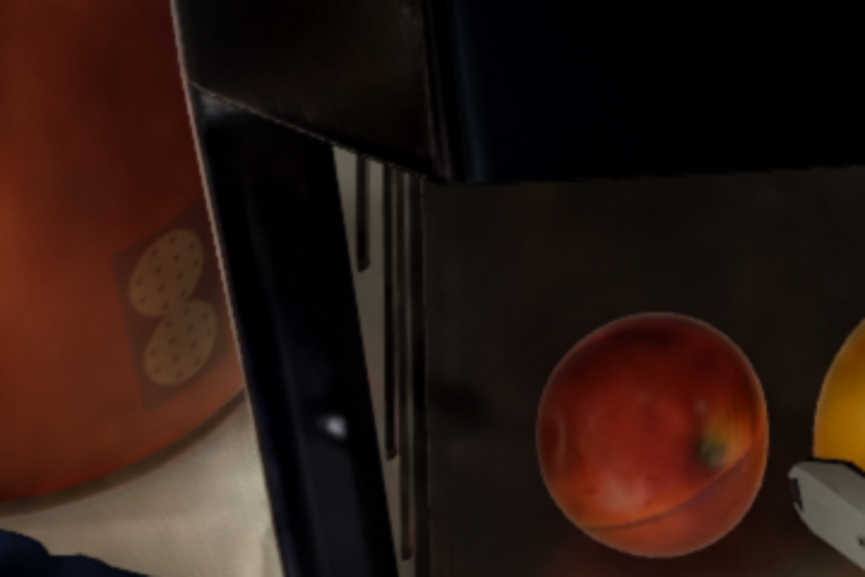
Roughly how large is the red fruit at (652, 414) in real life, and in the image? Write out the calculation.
Real size: about 6.4 cm
Opposite edges: (652, 312), (652, 557)
Size in the image = 557 - 312 = 245 px
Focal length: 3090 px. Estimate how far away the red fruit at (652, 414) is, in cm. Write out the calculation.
Distance from the camera = focal length * real size / size in the image = 3090 * 6.4 / 245 = 80.7 cm
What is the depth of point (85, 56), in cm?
85.1
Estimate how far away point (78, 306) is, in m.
0.900
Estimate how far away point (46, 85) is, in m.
0.848
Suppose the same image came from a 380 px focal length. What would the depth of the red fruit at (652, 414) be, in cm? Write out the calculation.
Distance from the camera = focal length * real size / size in the image = 380 * 6.4 / 245 = 9.9 cm
